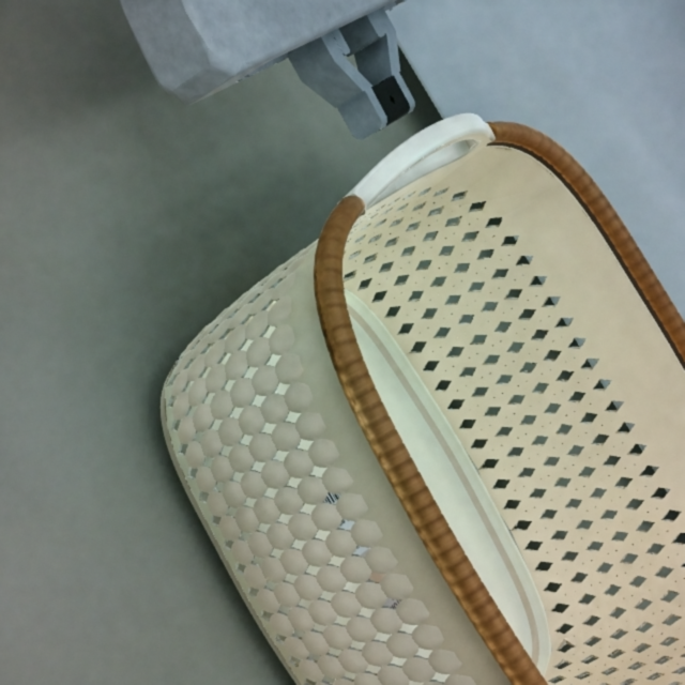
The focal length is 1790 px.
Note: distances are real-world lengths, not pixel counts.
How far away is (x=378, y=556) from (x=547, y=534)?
231 millimetres

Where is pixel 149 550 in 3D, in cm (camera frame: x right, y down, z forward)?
(-8.6, 9.3, 80.0)

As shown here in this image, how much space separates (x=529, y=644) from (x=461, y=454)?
10.7 cm

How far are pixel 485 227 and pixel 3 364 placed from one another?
0.259m

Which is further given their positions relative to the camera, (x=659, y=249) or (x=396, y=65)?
(x=659, y=249)

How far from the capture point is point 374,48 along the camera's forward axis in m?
0.794

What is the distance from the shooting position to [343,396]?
2.369 feet

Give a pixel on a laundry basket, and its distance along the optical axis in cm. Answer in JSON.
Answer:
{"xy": [377, 489], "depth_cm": 72.6}

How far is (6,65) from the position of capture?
2.788 ft

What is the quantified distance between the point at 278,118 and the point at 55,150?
0.532 ft

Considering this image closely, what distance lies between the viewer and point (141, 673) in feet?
2.534

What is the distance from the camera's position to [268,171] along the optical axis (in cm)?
95.1

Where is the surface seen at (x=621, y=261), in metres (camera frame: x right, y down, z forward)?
(0.137, -0.040, 0.879)

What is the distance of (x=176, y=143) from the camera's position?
2.985 ft

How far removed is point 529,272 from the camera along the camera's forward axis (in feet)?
2.967

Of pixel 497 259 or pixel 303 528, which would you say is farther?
pixel 497 259

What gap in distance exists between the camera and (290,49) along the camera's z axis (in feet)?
2.401

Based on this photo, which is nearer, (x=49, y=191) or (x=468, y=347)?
(x=49, y=191)
